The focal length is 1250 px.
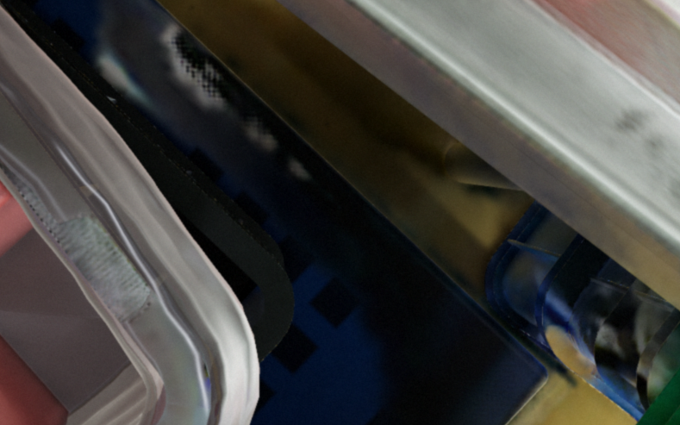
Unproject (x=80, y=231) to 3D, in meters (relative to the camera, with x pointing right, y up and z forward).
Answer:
(-0.103, -0.008, 0.492)

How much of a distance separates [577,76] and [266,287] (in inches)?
18.25

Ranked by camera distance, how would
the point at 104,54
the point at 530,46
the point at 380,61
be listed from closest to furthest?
the point at 530,46, the point at 380,61, the point at 104,54

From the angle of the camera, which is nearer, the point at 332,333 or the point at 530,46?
the point at 530,46

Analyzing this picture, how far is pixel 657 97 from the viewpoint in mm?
307

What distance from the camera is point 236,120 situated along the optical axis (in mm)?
984

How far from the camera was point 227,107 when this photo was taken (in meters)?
0.983

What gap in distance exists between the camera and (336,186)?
992 millimetres

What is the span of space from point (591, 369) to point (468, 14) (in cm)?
62.3

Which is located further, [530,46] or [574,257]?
[574,257]

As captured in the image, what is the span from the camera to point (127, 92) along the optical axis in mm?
977

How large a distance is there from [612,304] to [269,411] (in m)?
0.308

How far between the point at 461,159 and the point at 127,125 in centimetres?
37.5

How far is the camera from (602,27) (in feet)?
1.016

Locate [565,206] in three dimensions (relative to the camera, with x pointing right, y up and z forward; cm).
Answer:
(6.6, 0.2, 37.0)

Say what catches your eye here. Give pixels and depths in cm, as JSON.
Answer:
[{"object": "grey plastic bin", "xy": [95, 265], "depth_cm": 49.3}]

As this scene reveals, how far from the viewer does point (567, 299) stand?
884 millimetres

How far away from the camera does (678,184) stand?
308mm
